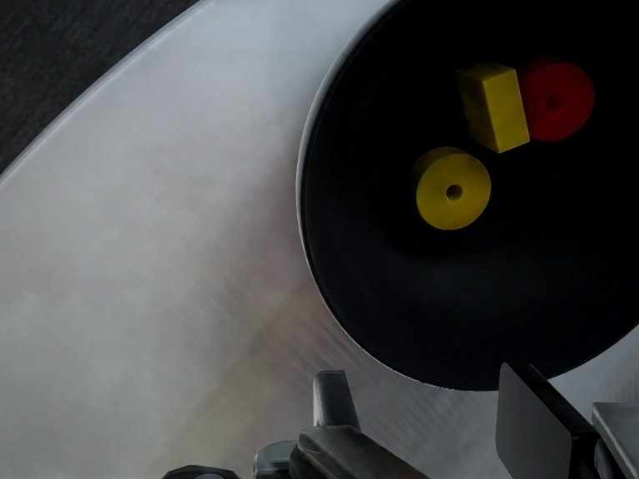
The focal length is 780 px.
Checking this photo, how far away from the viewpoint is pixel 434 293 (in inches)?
13.95

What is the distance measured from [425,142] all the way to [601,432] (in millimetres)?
234

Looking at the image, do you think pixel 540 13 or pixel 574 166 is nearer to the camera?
pixel 540 13

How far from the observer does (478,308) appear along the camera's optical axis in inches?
13.93

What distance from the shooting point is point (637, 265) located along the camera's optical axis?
334 mm

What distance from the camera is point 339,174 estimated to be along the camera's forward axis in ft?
1.090

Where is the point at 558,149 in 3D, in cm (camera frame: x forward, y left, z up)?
(35.7, -11.1, 4.2)

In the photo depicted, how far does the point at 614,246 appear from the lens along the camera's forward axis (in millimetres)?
345

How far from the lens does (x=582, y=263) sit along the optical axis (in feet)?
1.155

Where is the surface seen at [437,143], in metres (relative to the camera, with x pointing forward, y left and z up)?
(0.343, -0.052, 0.043)

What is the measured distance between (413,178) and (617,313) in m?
0.105

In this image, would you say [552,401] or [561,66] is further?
[561,66]

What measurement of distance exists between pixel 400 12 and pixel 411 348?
0.446ft

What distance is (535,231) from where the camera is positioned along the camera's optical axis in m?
0.365

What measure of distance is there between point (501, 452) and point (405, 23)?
193 mm

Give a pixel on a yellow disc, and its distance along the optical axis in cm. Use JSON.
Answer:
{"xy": [468, 204], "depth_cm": 34.0}

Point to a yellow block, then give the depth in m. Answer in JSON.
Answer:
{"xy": [495, 123], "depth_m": 0.314}

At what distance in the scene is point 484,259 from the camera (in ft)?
1.197

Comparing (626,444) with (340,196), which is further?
(340,196)
